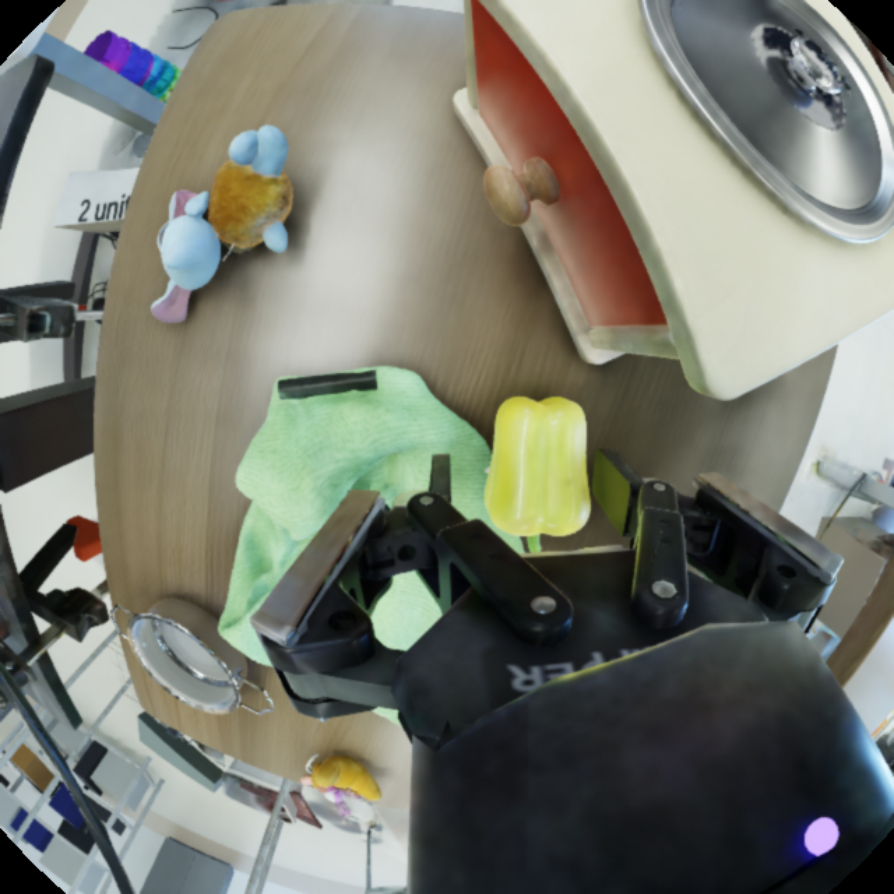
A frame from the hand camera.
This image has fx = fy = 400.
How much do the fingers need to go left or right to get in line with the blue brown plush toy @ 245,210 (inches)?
Left: 4.6 inches.

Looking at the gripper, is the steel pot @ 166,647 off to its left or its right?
Left.

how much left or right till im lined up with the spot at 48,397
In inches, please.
Left: 16.5 inches.

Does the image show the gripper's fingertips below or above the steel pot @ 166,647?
Above.

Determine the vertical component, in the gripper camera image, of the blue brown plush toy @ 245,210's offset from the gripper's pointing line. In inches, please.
Up: 4.5 inches.

